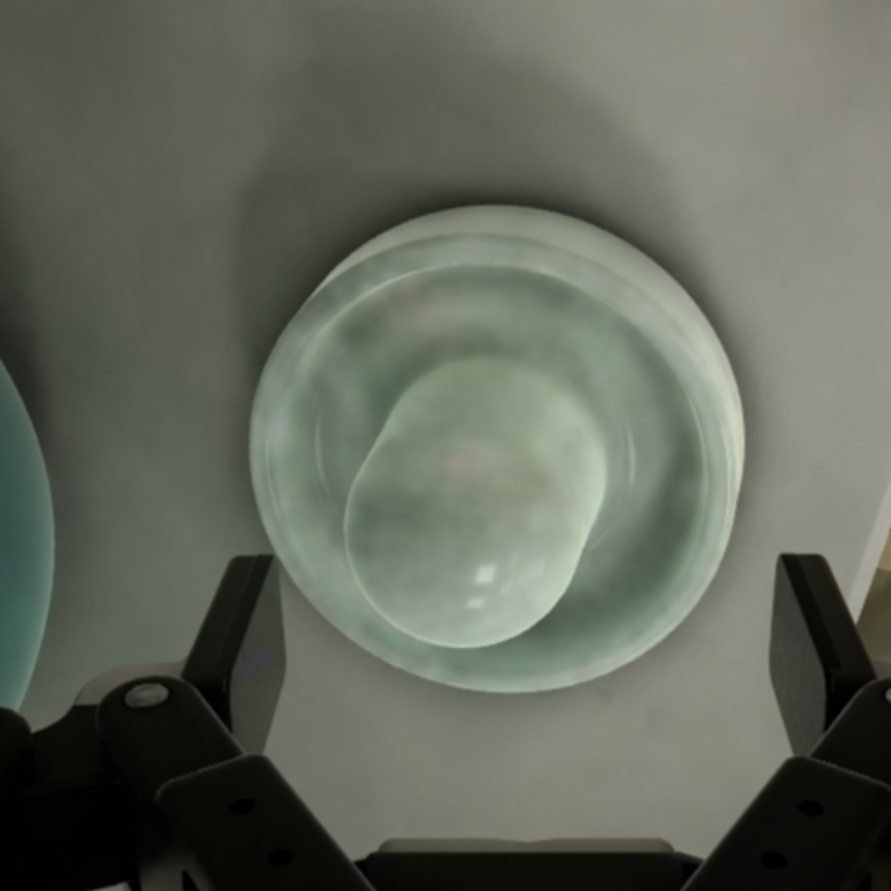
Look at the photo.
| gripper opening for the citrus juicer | 9.7 cm |
